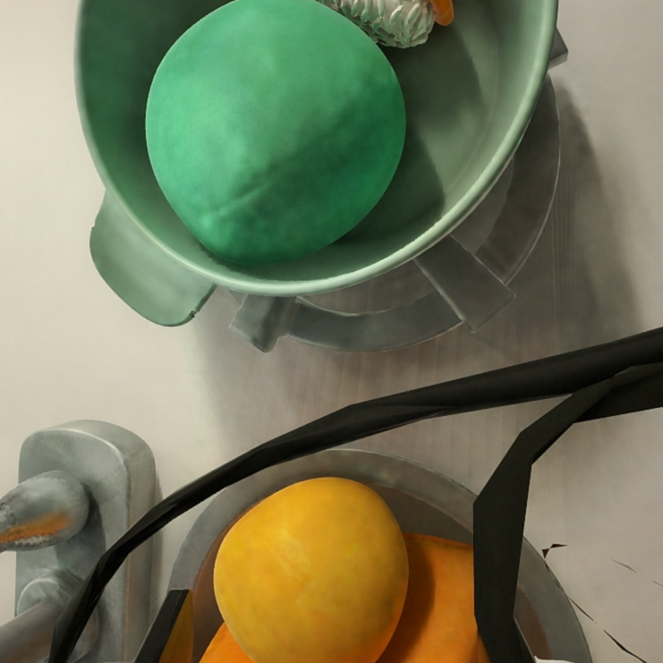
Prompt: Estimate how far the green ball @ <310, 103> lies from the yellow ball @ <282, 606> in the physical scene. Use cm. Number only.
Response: 13.9

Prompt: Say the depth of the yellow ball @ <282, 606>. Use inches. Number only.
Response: 7.1

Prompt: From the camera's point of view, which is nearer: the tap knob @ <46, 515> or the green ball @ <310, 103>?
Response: green ball

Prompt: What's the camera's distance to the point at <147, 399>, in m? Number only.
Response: 0.253

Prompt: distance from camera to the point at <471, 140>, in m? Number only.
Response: 0.167

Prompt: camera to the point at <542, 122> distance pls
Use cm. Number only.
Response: 18.5

